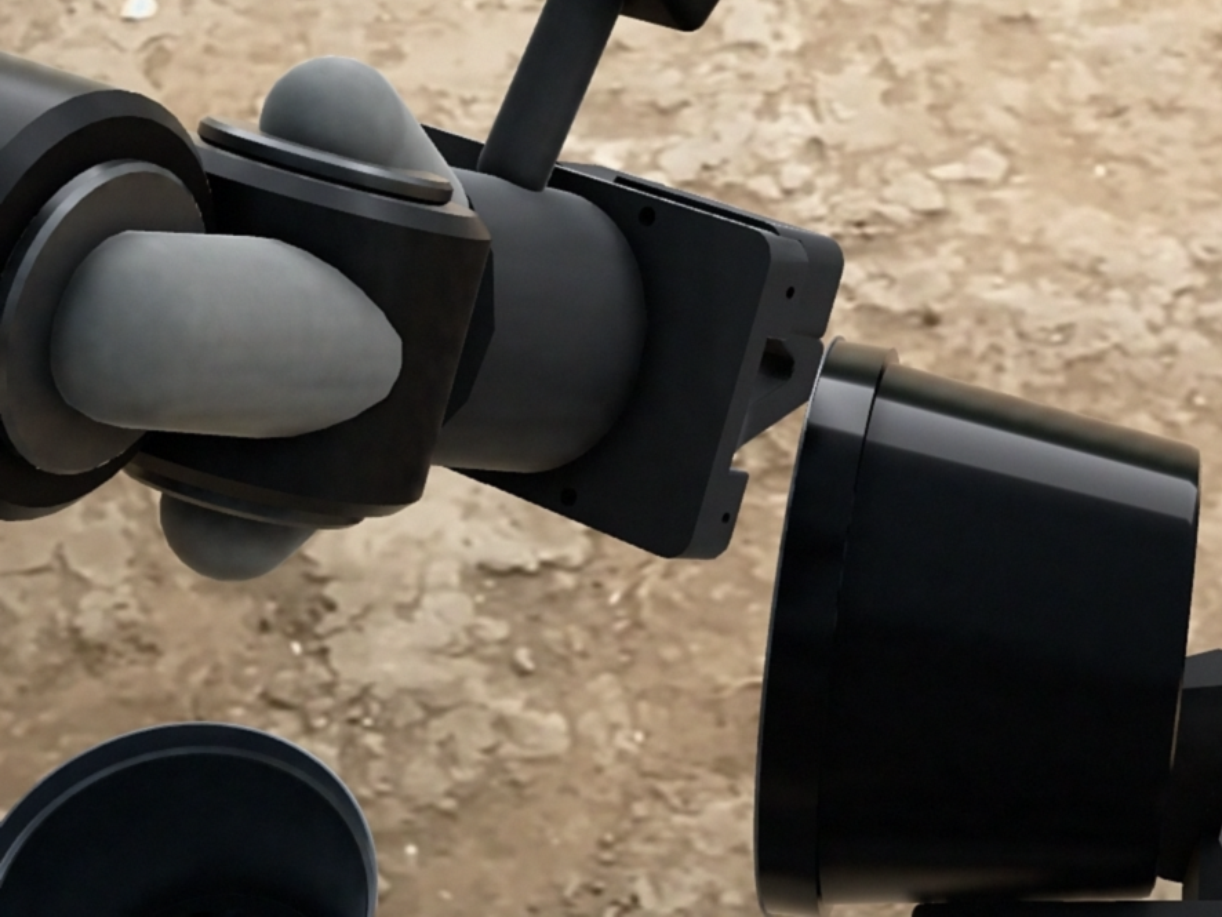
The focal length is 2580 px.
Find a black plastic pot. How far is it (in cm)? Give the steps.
Pixel: (996, 629)
Opposite edges: (769, 622), (1184, 670)
Apparent size = sqrt((1184 - 769)^2 + (670 - 622)^2) = 418 px
True size ≈ 9.4 cm
Distance = focal length * true size / apparent size = 2580 * 9.4 / 418 = 58.0 cm
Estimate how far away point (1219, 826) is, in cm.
70.5
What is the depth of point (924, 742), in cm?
58.0
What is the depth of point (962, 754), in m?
0.58
